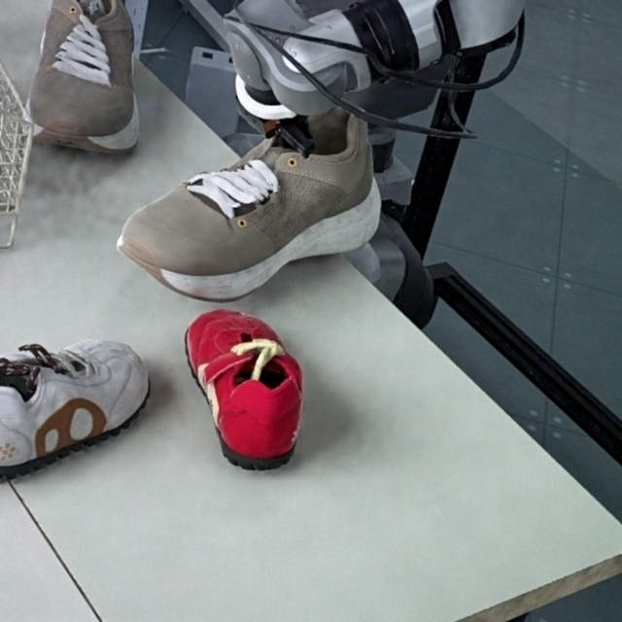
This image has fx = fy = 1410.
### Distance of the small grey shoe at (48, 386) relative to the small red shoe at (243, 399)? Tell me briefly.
That's roughly 13.5 cm.

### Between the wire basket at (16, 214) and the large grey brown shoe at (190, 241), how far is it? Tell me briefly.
Close to 16.3 cm.

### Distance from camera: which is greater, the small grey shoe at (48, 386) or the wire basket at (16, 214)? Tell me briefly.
The wire basket, I'd say.

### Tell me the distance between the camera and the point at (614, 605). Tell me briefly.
211.5 cm or so.

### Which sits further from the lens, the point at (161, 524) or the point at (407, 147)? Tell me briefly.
Looks like the point at (407, 147).

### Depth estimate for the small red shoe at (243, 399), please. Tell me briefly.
The small red shoe at (243, 399) sits about 98.2 cm away.

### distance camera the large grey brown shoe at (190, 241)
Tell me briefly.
Roughly 108.4 cm from the viewpoint.

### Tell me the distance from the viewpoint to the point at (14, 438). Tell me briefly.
The camera is 93.0 cm from the point at (14, 438).

